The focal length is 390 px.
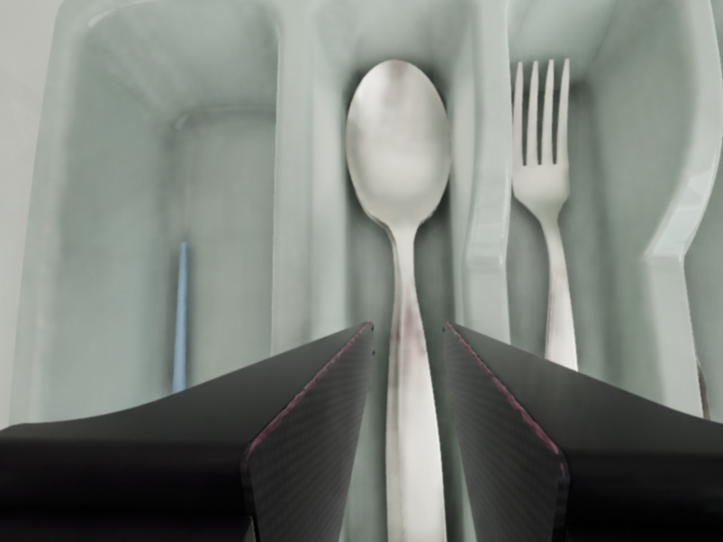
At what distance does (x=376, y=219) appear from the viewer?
6.37 inches

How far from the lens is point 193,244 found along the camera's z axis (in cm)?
18.4

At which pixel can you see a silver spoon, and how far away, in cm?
[411, 123], 16.9 cm

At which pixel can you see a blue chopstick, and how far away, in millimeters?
[182, 288], 177 millimeters

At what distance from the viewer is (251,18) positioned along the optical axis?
0.14 m

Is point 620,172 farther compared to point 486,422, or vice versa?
point 620,172

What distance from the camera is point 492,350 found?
0.250 ft

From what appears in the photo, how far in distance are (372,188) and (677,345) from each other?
0.415 feet

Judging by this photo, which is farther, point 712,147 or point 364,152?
point 364,152

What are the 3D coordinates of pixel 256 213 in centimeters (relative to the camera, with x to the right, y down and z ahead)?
(-4.7, -2.6, 18.2)

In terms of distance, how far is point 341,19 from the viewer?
14.4 cm

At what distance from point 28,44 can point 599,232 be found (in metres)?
0.30

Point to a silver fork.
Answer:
(546,192)

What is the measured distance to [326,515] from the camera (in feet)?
0.22

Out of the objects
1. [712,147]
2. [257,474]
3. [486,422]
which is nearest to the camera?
[257,474]

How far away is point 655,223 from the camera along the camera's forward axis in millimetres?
129

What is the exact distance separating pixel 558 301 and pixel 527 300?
2.0 centimetres

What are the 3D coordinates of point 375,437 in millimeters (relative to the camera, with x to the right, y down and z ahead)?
(6, 68, 162)

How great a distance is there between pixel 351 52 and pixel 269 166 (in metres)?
0.06

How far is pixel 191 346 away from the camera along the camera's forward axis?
0.18 m
